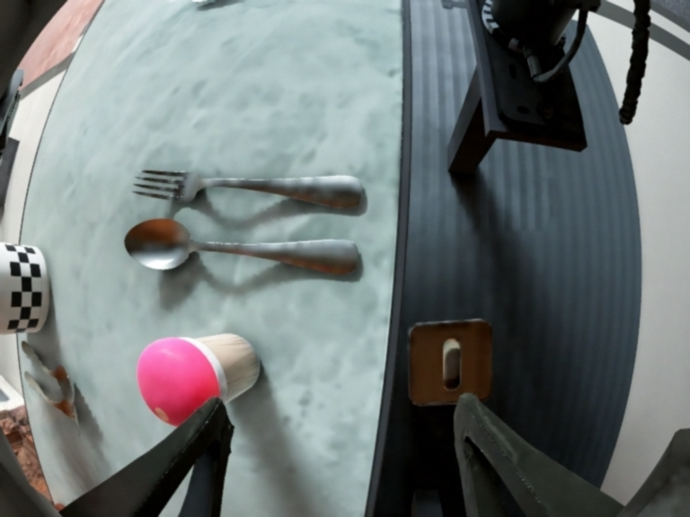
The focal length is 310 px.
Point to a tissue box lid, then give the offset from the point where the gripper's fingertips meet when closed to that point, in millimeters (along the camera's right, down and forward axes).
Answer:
(429, 374), offset (119, 111, 312)

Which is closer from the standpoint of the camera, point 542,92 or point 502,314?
point 542,92

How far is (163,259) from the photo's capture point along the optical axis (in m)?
0.221

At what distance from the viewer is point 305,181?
209 mm

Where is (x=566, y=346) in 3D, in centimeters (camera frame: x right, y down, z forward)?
(39.8, 15.7, 45.2)

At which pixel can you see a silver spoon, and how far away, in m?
[162, 242], 0.224 m

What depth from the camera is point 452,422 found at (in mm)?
472

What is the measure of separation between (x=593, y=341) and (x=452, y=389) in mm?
314

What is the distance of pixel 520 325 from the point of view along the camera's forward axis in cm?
46.9

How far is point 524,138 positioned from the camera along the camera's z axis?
0.632 ft

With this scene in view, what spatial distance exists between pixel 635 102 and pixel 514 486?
201mm

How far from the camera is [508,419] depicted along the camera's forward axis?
45.7 centimetres

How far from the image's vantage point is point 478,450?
8.0 cm

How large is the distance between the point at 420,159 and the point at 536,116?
34.6cm

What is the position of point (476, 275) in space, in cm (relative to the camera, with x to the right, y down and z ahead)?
(21.7, 2.7, 48.7)

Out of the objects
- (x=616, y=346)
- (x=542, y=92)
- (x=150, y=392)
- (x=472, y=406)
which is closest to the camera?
(x=472, y=406)

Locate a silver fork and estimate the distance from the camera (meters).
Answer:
[306,189], 0.208 meters

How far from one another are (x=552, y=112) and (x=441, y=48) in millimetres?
488

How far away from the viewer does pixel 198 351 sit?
148mm

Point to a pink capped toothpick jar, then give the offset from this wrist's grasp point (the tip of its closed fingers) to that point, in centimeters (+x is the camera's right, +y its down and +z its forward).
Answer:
(234, 356), offset (-6.6, 0.9, 8.4)

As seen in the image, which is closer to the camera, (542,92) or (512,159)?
(542,92)
